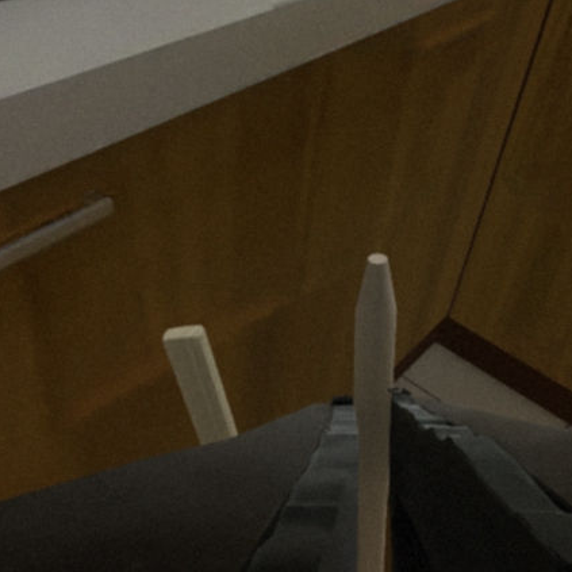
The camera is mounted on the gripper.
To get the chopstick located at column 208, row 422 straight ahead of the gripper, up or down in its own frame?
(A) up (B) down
B

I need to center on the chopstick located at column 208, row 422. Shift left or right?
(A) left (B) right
A

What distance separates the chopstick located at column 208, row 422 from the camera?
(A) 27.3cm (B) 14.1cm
B

